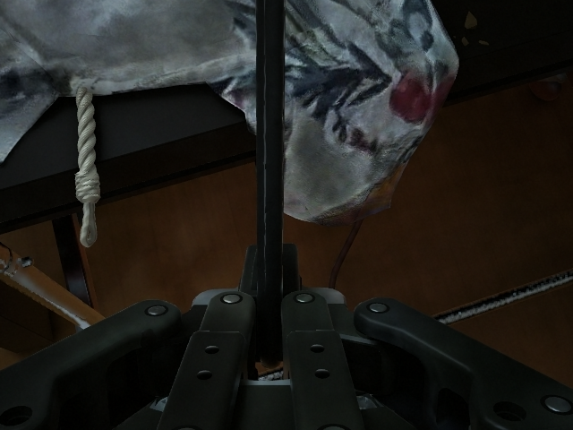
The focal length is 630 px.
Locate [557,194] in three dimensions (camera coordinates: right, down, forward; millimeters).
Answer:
(394, -29, 919)

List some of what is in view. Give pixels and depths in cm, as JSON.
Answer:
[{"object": "rope cord", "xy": [89, 180], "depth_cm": 41.6}]

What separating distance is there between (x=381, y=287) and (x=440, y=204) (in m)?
0.152

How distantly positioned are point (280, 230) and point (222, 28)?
288 mm

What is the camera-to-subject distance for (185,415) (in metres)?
0.112

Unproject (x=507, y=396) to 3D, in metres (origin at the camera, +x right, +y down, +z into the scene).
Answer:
(0.043, 0.035, 0.123)

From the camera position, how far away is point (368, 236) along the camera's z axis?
35.21 inches

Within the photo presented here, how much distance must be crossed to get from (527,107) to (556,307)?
0.307 metres

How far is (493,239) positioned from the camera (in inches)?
35.25

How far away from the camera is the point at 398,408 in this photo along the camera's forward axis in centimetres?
15.5

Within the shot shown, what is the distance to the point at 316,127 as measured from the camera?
0.452 meters

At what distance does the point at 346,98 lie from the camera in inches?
17.38

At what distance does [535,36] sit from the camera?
0.470 m

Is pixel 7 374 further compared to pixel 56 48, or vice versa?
pixel 56 48

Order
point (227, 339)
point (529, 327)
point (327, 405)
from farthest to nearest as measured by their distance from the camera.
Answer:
1. point (529, 327)
2. point (227, 339)
3. point (327, 405)

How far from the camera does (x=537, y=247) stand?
0.893 meters

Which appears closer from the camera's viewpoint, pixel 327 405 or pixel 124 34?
pixel 327 405

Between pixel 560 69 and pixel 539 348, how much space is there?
1.199 feet
